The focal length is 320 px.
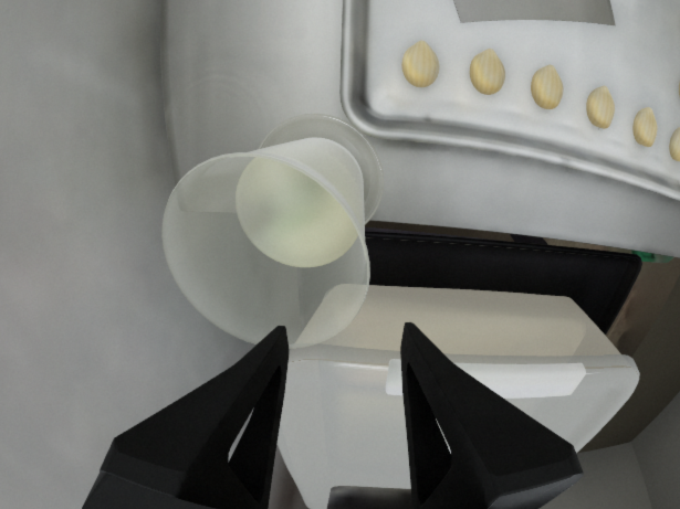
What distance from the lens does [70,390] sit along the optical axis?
189mm

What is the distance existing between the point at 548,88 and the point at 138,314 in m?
0.441

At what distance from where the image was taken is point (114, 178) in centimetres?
24.0

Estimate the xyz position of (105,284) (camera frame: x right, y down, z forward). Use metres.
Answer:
(-0.224, 0.027, 0.243)

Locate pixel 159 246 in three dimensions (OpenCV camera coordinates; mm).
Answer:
(-209, -10, 326)

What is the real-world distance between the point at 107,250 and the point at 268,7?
0.847ft

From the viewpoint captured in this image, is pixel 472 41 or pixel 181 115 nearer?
pixel 472 41

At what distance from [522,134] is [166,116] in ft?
1.071

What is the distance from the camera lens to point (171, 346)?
359 mm

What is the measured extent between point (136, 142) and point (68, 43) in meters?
0.130

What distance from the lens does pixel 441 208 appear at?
0.871 ft

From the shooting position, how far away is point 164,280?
13.38 inches

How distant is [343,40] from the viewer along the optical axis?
0.185 meters

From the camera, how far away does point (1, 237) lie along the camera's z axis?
0.128 m

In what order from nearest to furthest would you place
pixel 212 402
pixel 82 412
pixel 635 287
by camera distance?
pixel 212 402 < pixel 82 412 < pixel 635 287

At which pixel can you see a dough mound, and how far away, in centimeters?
(487,64), 18.5 centimeters

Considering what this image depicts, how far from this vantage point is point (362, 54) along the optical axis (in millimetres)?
206
